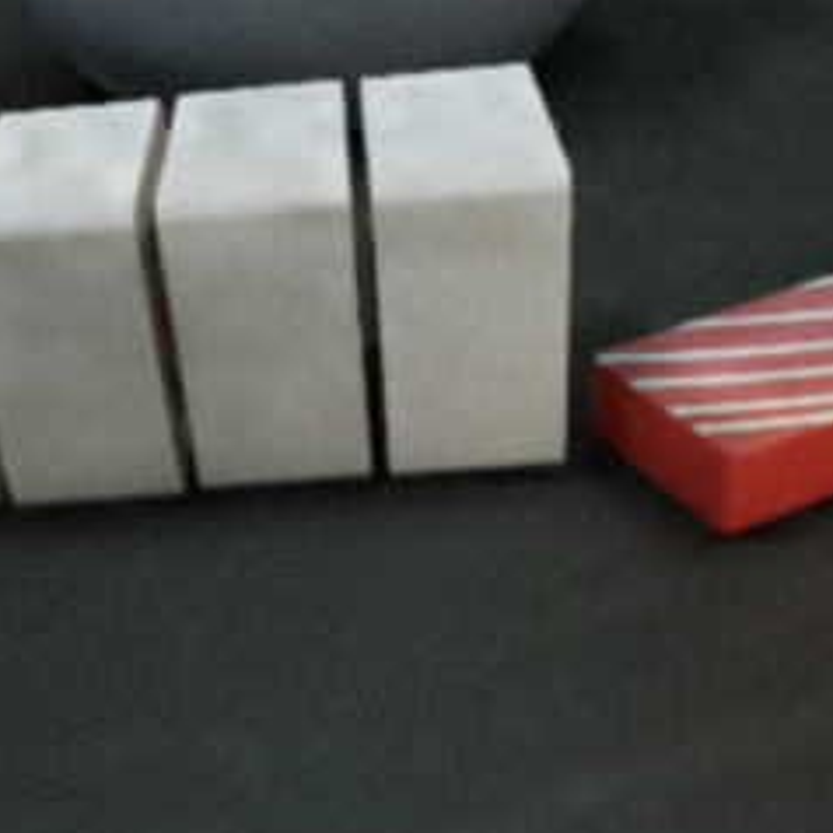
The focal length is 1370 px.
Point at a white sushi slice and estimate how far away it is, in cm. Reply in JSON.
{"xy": [278, 323], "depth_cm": 15.2}
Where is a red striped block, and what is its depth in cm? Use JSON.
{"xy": [729, 386], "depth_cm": 15.4}
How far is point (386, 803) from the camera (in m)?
0.125
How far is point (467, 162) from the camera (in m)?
0.146
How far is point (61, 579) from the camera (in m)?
0.157
